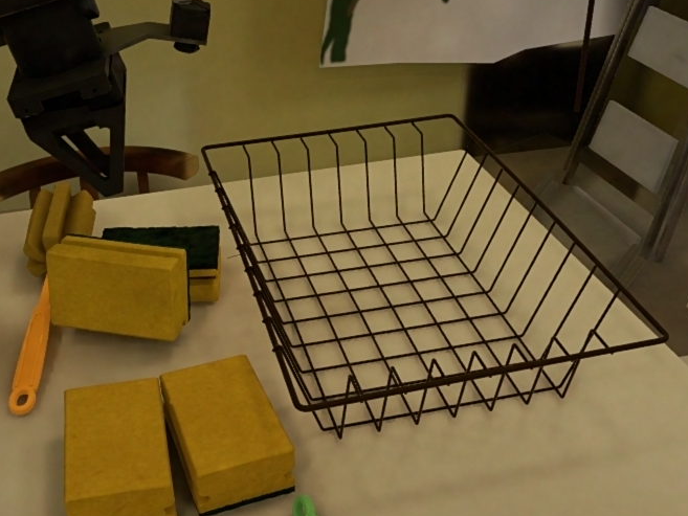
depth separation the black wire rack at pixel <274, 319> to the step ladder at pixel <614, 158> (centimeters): 167.3
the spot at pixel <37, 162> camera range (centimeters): 130.8
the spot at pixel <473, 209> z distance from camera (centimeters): 89.9
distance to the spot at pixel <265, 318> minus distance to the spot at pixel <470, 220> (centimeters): -28.0
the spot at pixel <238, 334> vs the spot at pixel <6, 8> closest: spot at pixel <6, 8>
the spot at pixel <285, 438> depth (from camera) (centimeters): 56.9
